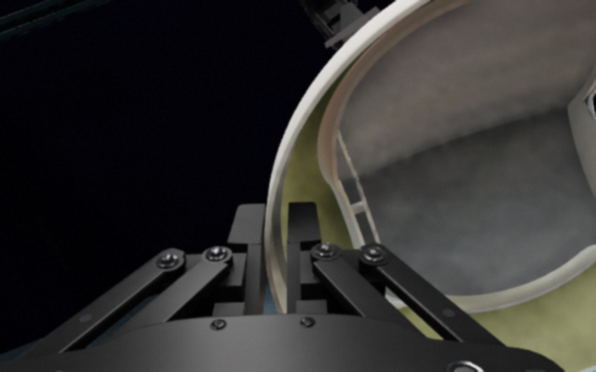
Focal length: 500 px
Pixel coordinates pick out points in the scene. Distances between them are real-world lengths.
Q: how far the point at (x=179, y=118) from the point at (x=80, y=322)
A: Roughly 1314 mm.
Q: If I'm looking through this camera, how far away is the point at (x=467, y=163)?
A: Somewhere near 197 mm.
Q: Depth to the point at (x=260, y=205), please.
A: Estimated at 133 mm.
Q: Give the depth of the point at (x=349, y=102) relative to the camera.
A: It's roughly 141 mm from the lens.
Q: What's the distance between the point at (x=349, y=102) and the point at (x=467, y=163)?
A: approx 79 mm
